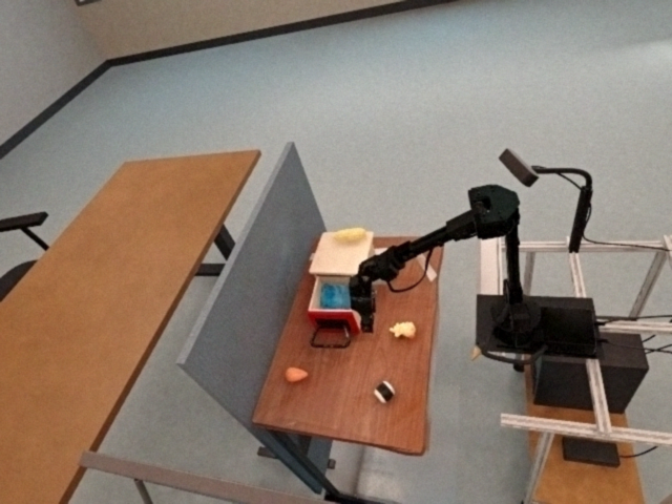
Input: Does the camera see the spot at 155,321 from a shorter distance than the spot at 353,407? Write 1 for yes and 0 for no.
Output: 0
Input: how much deeper in the frame is the spot at 113,185 than the spot at 113,287
A rough figure will do. Don't use digits.
Output: fifty centimetres
Input: depth check: the spot at 9,329 vs the drawer located at 345,320, which is farther
Output: the spot at 9,329
Input: Which is the more faraway one, the spot at 416,306 or the spot at 594,387?
Output: the spot at 416,306
Input: I need to know: is the yellow corn located at 344,236 over 50 centimetres from the camera? Write 1 for yes and 0 for no.
Output: 1
